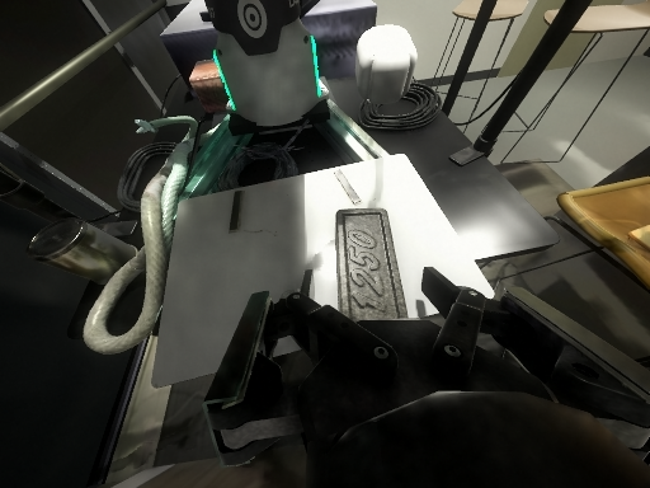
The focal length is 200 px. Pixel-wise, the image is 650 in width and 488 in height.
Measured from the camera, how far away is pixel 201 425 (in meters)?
0.922

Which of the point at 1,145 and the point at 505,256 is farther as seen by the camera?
the point at 1,145

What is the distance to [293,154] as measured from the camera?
364 mm

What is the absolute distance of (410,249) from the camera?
7.97 inches

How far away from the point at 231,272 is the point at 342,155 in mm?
258

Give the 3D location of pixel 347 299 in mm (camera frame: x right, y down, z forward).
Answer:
(17, 43, 155)

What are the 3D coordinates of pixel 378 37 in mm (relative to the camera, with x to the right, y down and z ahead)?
(102, -391, 377)

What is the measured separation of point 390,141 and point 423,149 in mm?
62

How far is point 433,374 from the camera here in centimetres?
6.9

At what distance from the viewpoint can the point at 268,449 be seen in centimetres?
86.2

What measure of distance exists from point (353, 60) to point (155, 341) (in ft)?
5.175

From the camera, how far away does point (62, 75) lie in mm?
798

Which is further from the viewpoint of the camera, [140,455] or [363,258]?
[140,455]

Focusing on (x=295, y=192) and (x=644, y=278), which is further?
(x=644, y=278)

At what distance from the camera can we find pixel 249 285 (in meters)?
0.194

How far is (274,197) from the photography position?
9.64 inches

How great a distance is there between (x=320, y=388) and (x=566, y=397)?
0.271 ft
